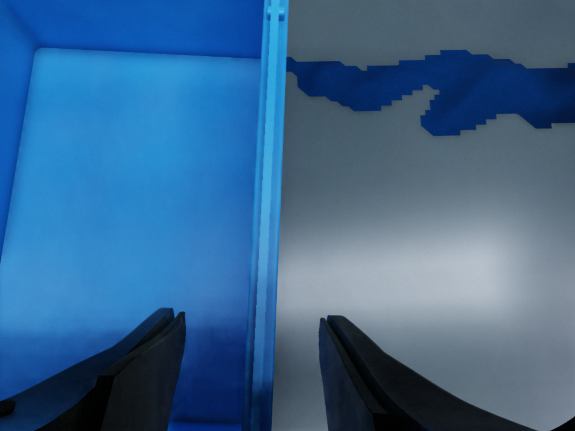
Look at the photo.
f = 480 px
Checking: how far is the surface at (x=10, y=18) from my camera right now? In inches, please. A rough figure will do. 9 inches.
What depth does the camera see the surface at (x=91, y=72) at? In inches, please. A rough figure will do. 10 inches.
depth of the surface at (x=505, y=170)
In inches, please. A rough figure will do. 10 inches.
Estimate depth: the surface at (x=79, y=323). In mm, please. 227 millimetres.
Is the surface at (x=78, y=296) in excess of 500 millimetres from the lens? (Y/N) N.
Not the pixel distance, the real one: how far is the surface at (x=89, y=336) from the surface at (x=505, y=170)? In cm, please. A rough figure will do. 23 centimetres.
